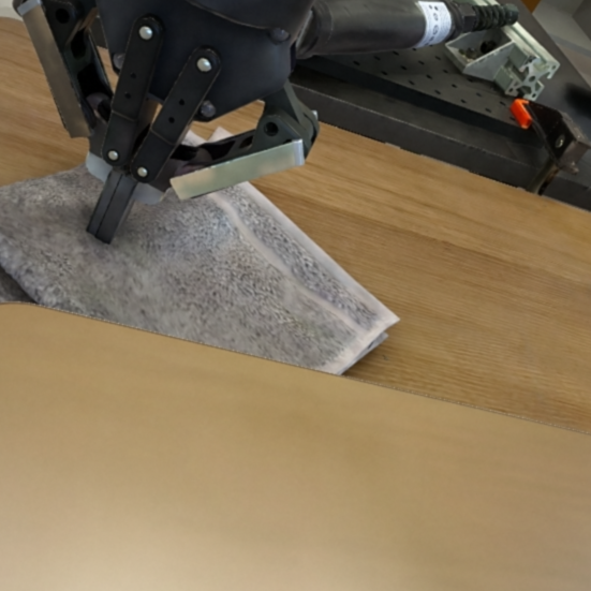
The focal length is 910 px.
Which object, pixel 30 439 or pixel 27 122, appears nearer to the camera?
pixel 30 439

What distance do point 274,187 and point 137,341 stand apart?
35.2 cm

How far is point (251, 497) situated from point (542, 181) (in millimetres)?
600

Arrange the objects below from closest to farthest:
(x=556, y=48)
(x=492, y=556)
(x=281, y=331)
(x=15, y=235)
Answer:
(x=492, y=556), (x=15, y=235), (x=281, y=331), (x=556, y=48)

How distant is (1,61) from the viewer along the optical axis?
1.706ft

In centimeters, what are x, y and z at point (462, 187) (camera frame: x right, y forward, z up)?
(12.2, 67.4, 7.9)

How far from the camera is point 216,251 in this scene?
441 millimetres

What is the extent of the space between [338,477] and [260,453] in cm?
1.9

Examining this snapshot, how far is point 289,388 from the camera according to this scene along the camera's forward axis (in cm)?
22.2

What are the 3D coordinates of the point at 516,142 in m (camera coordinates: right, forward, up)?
(0.186, 0.774, 0.129)

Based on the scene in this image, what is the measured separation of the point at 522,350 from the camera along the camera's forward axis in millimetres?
543

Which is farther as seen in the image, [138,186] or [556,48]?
[556,48]

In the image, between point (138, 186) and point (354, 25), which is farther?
point (354, 25)

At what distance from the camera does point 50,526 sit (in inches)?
6.51

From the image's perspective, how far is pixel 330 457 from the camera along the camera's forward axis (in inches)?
8.32

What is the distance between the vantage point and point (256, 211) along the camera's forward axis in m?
0.480

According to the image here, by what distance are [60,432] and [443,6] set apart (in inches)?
25.10

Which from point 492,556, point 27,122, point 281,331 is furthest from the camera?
point 27,122

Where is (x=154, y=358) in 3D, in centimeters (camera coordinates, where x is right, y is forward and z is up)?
(-3.2, 20.8, -1.5)

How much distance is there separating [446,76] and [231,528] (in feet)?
2.164

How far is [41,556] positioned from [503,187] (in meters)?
0.598

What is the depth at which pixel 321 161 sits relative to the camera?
60.5 cm

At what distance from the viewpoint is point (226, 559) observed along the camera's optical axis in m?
0.178
